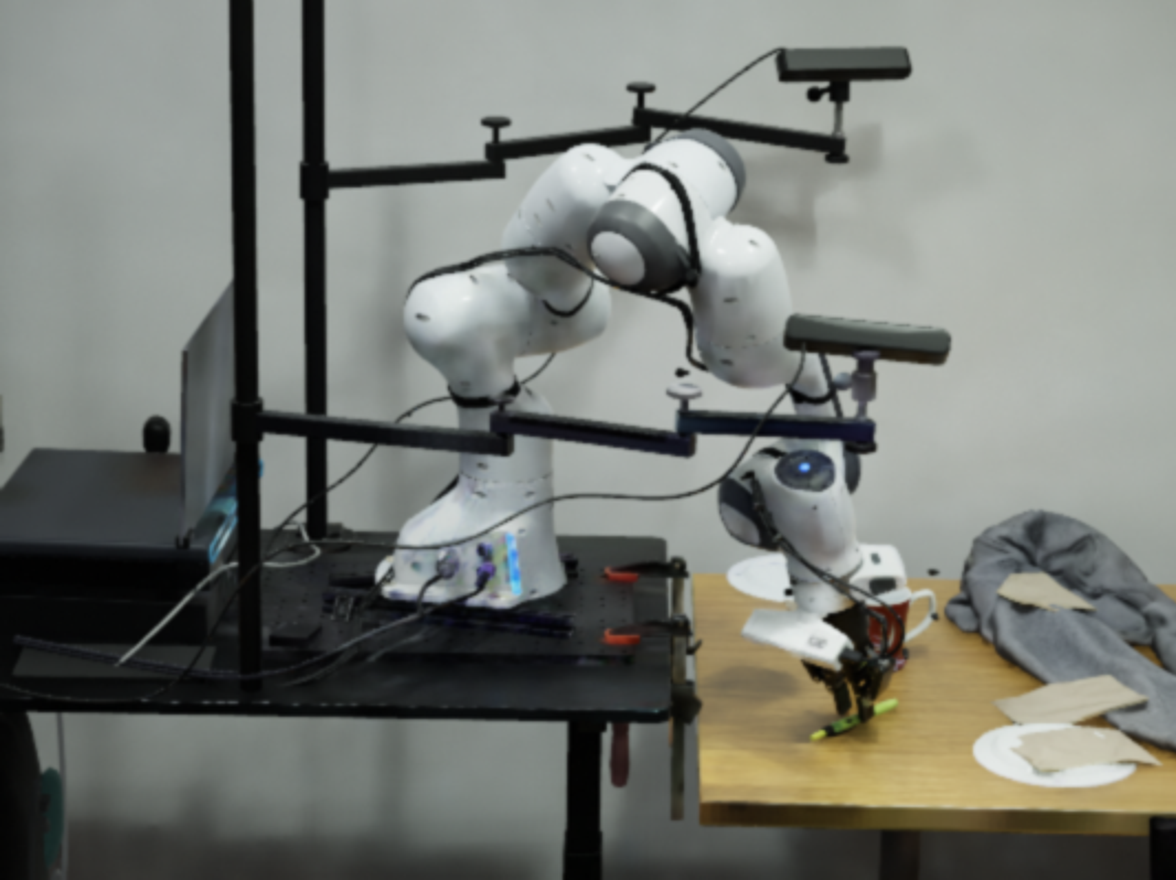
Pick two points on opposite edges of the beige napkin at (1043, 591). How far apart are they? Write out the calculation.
True size ~ 10.4 cm
Opposite edges: (1004, 583), (1085, 600)
Size in pixels = sqrt((1085 - 1004)**2 + (600 - 583)**2) = 83 px
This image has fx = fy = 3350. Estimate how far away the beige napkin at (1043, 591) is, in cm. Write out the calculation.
Depth = focal length * true size / size in pixels = 3350 * 10.4 / 83 = 419.8 cm
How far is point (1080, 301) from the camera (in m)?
4.471
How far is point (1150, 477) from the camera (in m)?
4.547
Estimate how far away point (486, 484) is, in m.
3.905
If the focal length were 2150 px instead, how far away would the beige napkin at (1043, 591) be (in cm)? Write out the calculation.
Depth = focal length * true size / size in pixels = 2150 * 10.4 / 83 = 269.4 cm
